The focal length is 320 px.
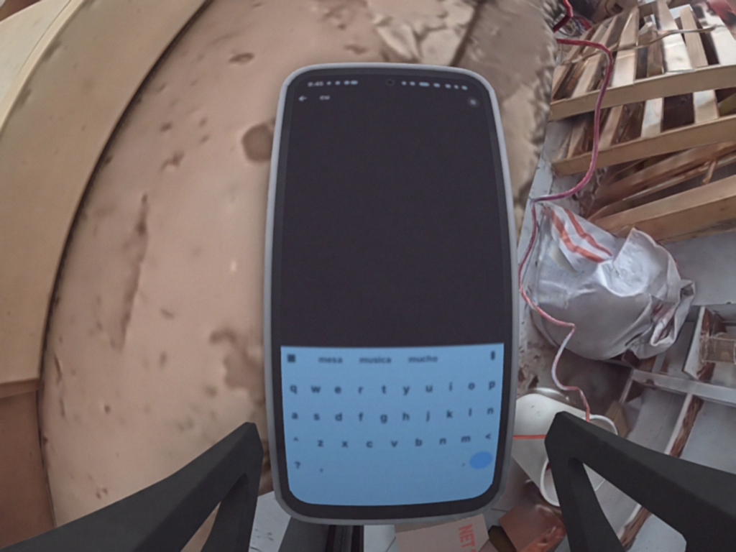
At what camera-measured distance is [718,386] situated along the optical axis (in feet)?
1.512

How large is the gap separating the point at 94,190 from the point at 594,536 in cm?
23.2

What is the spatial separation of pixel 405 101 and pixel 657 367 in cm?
132.6

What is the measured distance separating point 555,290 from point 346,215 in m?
1.055

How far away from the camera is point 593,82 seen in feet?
2.668

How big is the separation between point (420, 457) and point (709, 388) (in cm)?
102.4

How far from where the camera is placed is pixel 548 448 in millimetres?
83

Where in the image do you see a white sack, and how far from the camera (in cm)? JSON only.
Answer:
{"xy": [626, 274], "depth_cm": 73.3}

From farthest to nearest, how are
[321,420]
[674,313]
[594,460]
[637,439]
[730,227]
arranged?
[637,439] > [674,313] > [730,227] > [321,420] > [594,460]

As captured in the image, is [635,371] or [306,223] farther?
[635,371]

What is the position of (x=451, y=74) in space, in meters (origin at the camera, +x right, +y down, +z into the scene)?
(0.032, -0.078, 0.106)

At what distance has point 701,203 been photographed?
0.497 metres

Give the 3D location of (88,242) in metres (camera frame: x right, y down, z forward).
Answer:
(-0.131, -0.016, 0.112)

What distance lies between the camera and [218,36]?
118mm

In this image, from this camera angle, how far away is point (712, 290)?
0.538 m

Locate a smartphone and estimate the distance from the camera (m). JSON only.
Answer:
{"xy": [389, 199], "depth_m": 0.101}

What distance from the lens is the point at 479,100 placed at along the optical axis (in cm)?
10.5

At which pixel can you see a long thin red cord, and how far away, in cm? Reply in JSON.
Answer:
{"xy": [599, 98], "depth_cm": 33.8}

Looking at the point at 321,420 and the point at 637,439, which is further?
the point at 637,439

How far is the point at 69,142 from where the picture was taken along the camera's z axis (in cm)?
9.0
